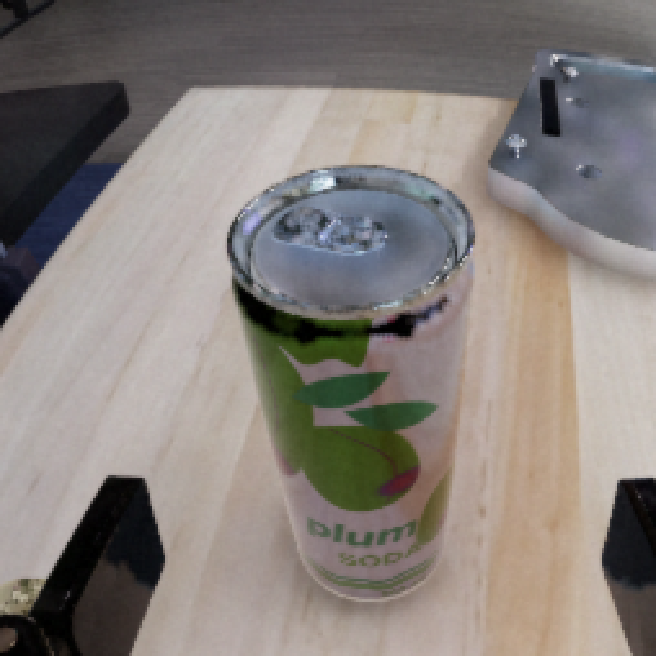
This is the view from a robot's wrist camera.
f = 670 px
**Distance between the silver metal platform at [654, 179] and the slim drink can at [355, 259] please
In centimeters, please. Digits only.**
29.6

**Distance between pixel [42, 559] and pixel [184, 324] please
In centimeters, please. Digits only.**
13.3

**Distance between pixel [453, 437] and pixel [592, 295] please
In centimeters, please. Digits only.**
18.5

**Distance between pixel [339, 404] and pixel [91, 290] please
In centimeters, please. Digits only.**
25.2

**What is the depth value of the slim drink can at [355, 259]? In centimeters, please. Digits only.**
13.4

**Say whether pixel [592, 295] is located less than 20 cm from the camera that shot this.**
no

